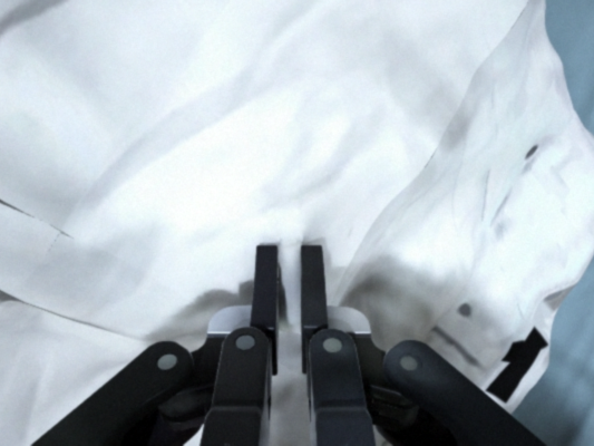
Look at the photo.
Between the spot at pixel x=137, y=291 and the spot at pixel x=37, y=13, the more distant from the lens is the spot at pixel x=137, y=291.
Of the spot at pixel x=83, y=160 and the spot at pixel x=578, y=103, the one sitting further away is the spot at pixel x=578, y=103.
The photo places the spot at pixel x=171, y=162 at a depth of 6.1 inches.
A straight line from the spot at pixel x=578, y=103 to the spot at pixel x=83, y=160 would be 12.7 inches long.
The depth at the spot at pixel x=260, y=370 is 4.4 inches.
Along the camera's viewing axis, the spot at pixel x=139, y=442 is 4.8 inches out.
